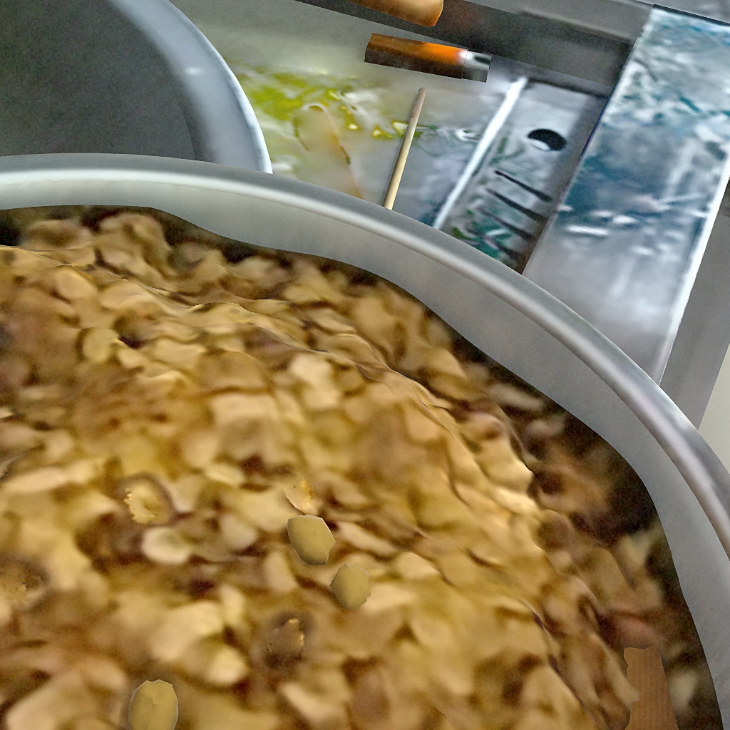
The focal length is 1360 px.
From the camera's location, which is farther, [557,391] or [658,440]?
[557,391]

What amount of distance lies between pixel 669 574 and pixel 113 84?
19.08 inches

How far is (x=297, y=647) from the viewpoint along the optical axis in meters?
0.344

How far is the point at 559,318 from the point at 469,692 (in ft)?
0.468

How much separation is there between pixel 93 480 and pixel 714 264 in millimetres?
720

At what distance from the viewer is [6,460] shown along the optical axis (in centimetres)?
37.4

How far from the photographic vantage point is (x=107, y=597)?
34.5 cm

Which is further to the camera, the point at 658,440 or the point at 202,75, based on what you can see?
the point at 202,75

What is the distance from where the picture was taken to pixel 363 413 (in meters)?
0.403

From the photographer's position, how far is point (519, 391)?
45.6 centimetres

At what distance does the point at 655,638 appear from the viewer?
0.405 meters

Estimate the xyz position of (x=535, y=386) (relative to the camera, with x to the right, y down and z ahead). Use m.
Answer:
(0.057, 0.007, 0.456)

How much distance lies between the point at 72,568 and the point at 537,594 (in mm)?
131

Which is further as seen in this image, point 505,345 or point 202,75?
point 202,75

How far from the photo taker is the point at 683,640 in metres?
0.401

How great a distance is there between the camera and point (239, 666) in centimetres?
33.5

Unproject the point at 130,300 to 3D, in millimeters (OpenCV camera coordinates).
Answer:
(-73, -20, 421)
